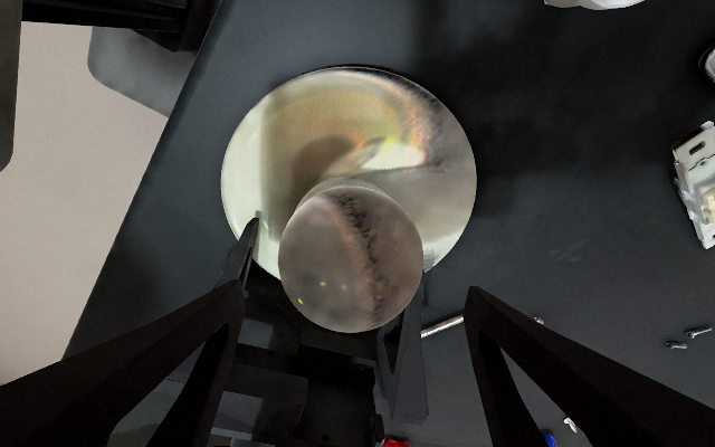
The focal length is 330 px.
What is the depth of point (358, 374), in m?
0.228
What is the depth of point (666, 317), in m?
0.244
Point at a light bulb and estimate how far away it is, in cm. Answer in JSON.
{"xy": [342, 281], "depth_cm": 10.7}
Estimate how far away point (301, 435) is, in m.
0.169
